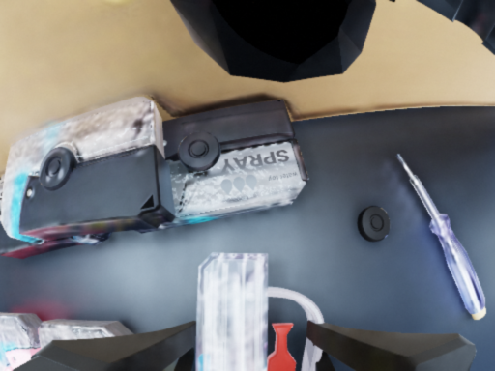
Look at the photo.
Give the sideways, vertical and forward/back distances from the fingertips to the screwdriver. -> Right by 12.8 centimeters, up by 1.5 centimeters, forward by 0.8 centimeters
In the wrist view, how should the gripper be shifted to sit in line with the small black round disc? -> Right by 6.8 centimeters, up by 4.5 centimeters
how much further forward from the fingertips to the small black round disc -> 2.3 centimeters
